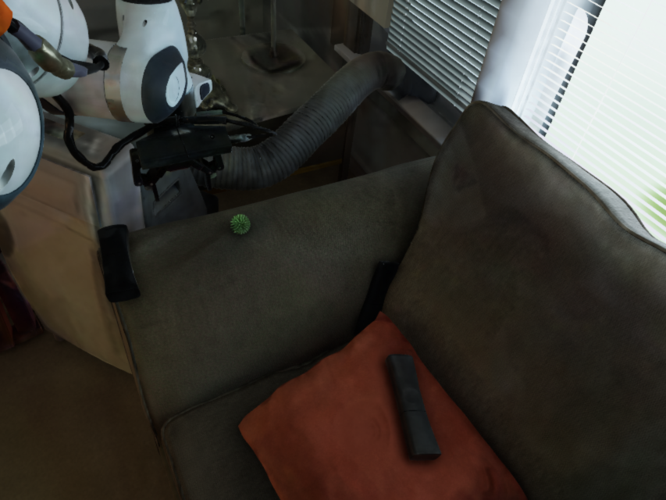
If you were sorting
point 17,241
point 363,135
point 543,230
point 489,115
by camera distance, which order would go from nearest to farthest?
point 543,230 < point 489,115 < point 17,241 < point 363,135

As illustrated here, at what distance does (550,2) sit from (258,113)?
884 mm

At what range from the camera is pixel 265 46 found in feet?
6.285

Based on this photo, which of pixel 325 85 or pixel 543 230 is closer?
pixel 543 230

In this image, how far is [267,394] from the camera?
1034mm

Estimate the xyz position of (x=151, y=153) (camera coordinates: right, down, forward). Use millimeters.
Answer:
(-258, -137, 713)

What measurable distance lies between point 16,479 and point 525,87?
5.286ft

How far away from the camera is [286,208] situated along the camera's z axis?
106.6 cm

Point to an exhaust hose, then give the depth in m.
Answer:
[386,69], 1.640 m

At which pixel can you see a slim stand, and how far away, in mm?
(268,63), 1822 mm

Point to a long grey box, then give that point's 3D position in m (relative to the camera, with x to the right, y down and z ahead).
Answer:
(417, 441), at (0.138, 0.313, 0.828)

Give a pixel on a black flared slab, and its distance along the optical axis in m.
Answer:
(121, 273), 0.880 m

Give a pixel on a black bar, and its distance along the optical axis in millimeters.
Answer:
(373,302), 1101 millimeters

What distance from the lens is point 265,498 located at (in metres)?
0.906

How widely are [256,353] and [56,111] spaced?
0.585m

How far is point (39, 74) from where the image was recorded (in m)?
0.388

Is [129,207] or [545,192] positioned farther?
[129,207]

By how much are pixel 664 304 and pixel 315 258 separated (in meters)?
0.596

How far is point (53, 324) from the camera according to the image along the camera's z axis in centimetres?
145.8

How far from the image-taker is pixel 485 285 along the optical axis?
96.1 centimetres

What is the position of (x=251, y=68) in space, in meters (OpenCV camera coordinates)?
(-0.295, -0.652, 1.807)

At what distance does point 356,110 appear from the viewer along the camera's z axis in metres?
1.753
